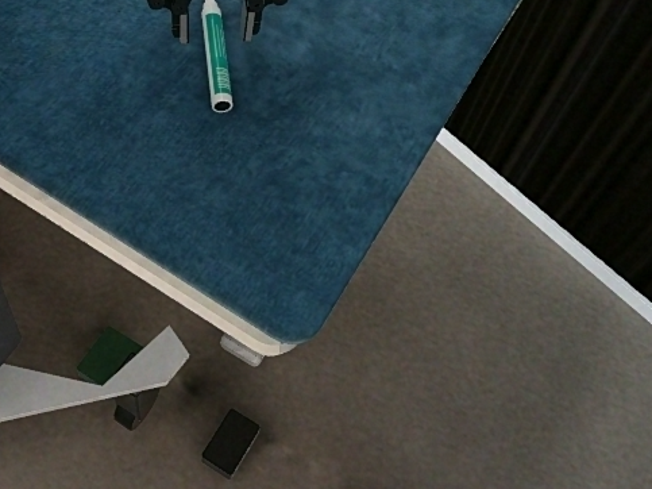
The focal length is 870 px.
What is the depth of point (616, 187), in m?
1.296
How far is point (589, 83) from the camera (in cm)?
123.0
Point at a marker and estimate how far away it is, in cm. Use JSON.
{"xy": [208, 15], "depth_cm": 75.0}
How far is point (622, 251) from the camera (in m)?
1.359
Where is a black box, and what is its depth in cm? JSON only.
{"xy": [231, 441], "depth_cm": 125.6}
